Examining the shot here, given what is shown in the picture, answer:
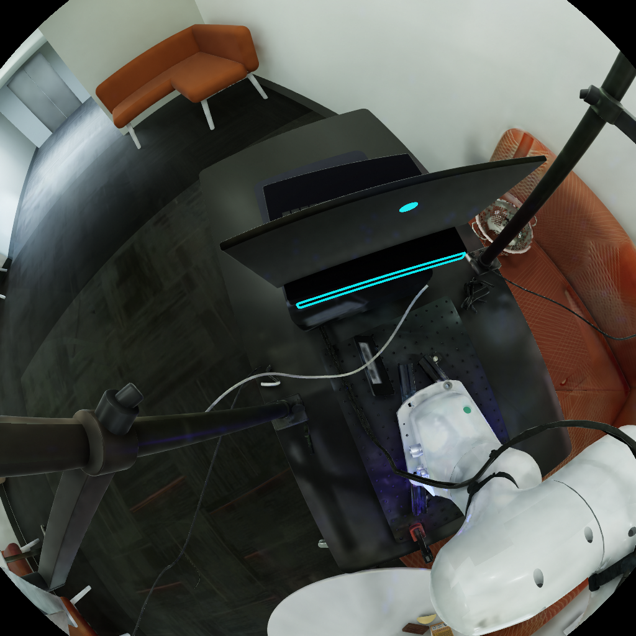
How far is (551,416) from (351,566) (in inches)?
22.06

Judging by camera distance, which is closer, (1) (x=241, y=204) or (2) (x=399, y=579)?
(2) (x=399, y=579)

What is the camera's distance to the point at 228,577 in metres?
1.04

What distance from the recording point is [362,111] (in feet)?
2.49

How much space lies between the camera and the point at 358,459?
50.3cm

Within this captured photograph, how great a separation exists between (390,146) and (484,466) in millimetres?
816

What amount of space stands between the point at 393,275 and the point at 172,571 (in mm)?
2064

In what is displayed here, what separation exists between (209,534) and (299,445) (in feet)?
4.09

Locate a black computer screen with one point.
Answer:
(379,231)

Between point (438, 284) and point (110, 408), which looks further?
point (438, 284)

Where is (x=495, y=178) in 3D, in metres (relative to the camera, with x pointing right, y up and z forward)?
(0.201, 0.158, 0.243)

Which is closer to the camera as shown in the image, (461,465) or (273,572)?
(461,465)

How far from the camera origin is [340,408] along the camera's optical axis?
535 mm

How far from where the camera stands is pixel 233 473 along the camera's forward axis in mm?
1214

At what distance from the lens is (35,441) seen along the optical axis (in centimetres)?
7.0

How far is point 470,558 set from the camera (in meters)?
0.12

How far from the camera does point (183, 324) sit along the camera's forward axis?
1464 mm

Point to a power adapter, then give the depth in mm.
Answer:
[381, 388], 486 mm

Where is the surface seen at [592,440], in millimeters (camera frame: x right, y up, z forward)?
(1061, -475, 622)
